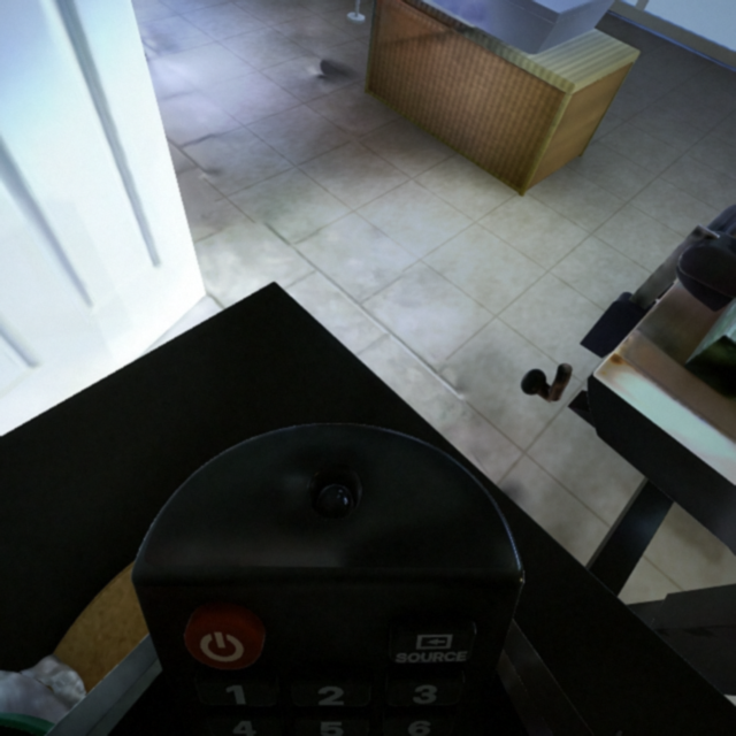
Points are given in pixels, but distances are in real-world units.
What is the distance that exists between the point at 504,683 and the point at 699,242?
41.4 cm

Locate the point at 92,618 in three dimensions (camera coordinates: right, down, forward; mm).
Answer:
(-119, 108, 191)

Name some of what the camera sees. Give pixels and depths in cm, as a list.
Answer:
- black remote (299, 546): 5.0 cm

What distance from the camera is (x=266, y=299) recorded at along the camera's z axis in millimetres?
311

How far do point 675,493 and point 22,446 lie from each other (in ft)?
1.64

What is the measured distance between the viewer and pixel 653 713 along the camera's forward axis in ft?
0.68

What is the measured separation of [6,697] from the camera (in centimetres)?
13.1

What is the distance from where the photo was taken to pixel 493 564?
0.163ft

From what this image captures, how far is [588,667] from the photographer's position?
8.46 inches

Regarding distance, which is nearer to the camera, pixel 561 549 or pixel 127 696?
pixel 127 696

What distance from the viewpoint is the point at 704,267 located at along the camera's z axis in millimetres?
344

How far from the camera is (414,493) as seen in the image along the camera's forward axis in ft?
0.18

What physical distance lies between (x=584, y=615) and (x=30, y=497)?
0.29 metres

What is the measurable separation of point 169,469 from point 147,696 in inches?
7.90

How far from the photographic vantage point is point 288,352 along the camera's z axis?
11.41 inches

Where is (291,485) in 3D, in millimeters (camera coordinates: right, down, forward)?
(-9, 15, 55)

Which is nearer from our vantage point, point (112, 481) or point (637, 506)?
point (112, 481)

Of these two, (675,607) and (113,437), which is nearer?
(113,437)
